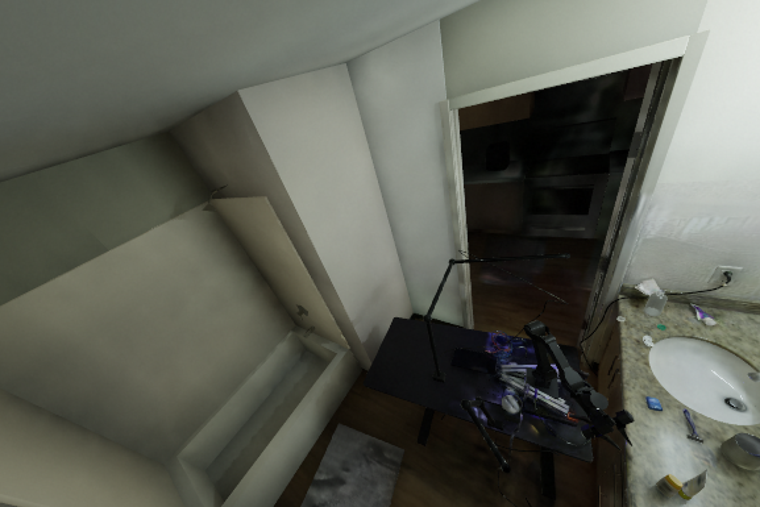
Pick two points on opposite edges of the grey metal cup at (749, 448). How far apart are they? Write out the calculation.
True span ~ 11.7 cm
Opposite edges: (737, 464), (758, 437)
Span in pixels = sqrt((758 - 737)**2 + (464 - 437)**2) = 34 px
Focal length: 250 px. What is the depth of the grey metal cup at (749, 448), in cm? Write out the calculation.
Distance from the camera = focal length * true span / span in pixels = 250 * 11.7 / 34 = 86.0 cm
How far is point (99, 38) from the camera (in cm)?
34.2
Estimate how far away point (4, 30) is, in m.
0.27
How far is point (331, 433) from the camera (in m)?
2.20
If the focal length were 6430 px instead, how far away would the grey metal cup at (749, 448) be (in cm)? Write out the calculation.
Distance from the camera = focal length * true span / span in pixels = 6430 * 11.7 / 34 = 2212.7 cm
